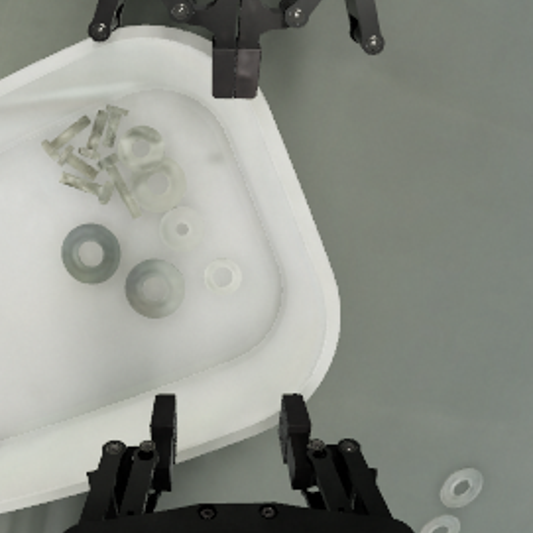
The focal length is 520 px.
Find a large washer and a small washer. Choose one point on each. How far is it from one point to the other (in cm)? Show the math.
Large washer: pixel (75, 264), depth ≈ 23.8 cm
Small washer: pixel (168, 235), depth ≈ 23.9 cm
Difference in the image plane ≈ 4.7 cm
Depth difference = 23.9 - 23.8 = 0.1 cm
Straight-line distance = sqrt(difference in the image plane^2 + depth difference^2) = sqrt(4.7^2 + 0.1^2) = 4.7 cm
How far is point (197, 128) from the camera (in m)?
0.240
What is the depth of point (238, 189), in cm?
24.3
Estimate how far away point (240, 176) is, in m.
0.241
